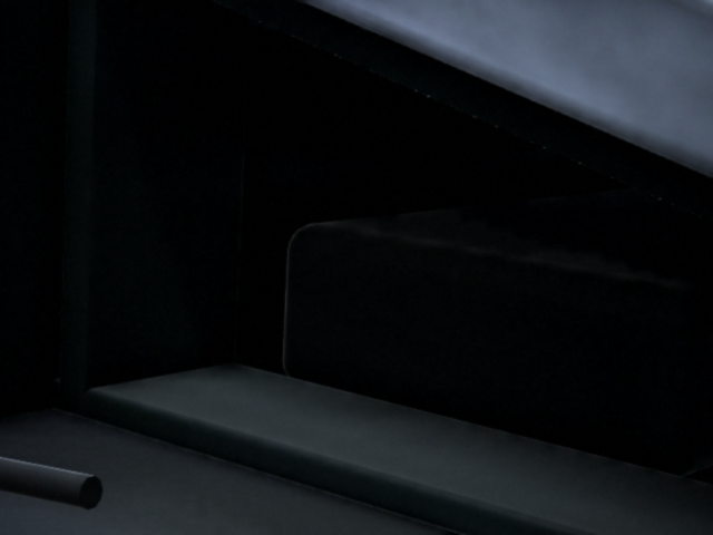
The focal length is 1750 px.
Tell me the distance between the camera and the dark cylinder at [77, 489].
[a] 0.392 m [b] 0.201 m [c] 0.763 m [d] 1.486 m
[b]

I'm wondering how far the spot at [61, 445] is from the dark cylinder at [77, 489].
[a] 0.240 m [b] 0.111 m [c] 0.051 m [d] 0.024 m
[b]

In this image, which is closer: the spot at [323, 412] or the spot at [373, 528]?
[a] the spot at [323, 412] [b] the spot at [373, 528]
[b]

